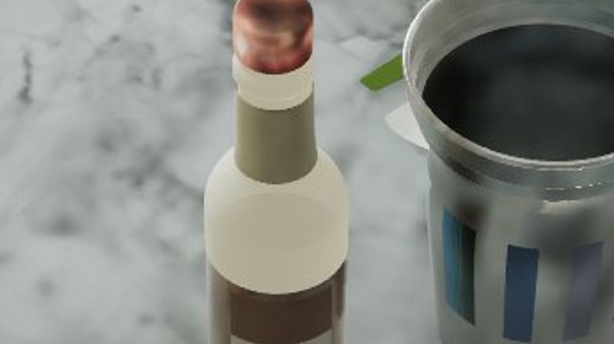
Which is closest to the camera between point (510,203) and point (91,96)? point (510,203)
Point (565,279) is how far from the camera? Give it in cm. Round it. Write numbers in words. ninety-seven centimetres
Estimate how far from the lens the grey tapered container seen at (575,46) is. Give it in cm. Round it. Write numbers in words. one hundred centimetres
What's the camera depth reading for point (492,261)? Give it in cm. Round it. Write numbers in words. ninety-seven centimetres
